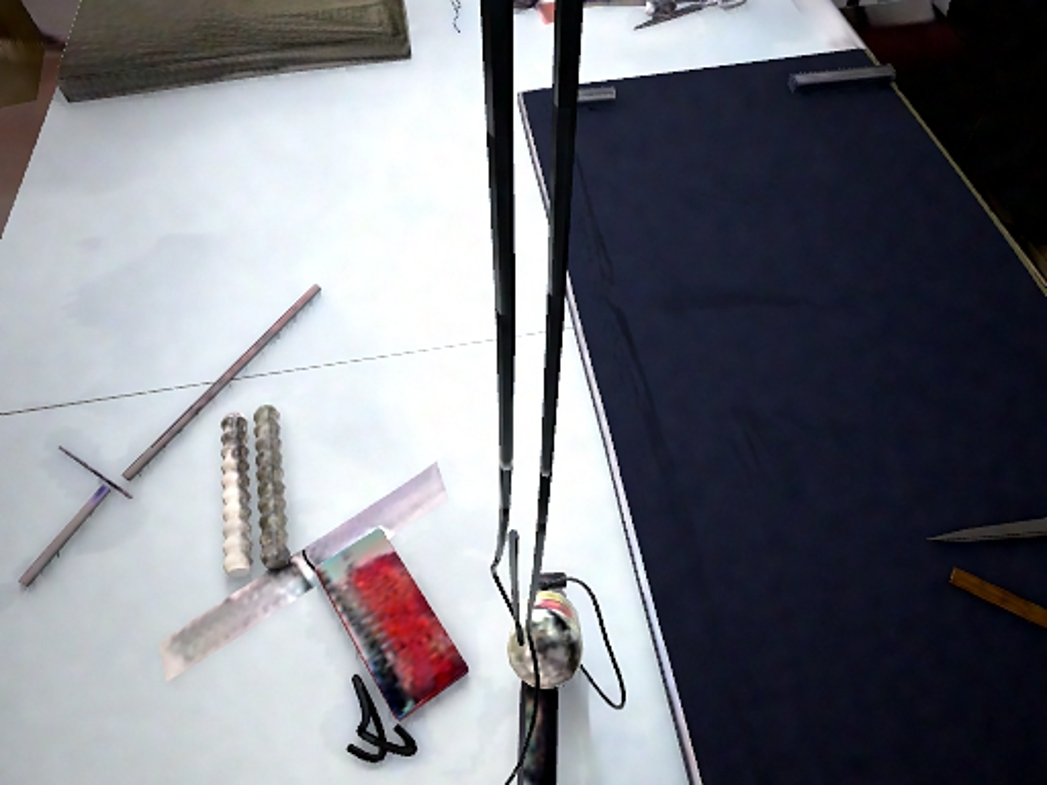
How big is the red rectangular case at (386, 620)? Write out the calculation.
Actual span: about 21.7 cm
Edges: (342, 550), (434, 696)
Span in pixels = sqrt((434 - 342)^2 + (696 - 550)^2) = 173 px
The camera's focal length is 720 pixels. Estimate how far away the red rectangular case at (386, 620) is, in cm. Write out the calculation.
Depth = focal length * actual span / span in pixels = 720 * 21.7 / 173 = 90.3 cm
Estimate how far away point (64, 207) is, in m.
1.34
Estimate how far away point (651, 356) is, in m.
1.06
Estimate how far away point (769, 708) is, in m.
0.79
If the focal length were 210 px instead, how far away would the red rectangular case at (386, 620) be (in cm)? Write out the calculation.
Depth = focal length * actual span / span in pixels = 210 * 21.7 / 173 = 26.3 cm
